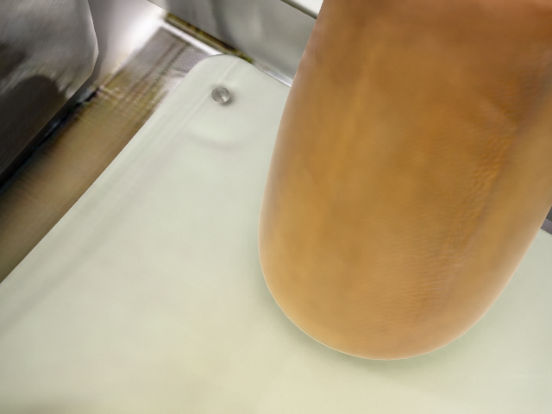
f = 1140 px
| point [178, 220]-point [489, 153] closer to camera | point [489, 153] |
| measured depth of point [192, 228] | 610 mm |
| point [50, 235] camera depth | 604 mm |
| lens-to-point [543, 186] distance | 450 mm |
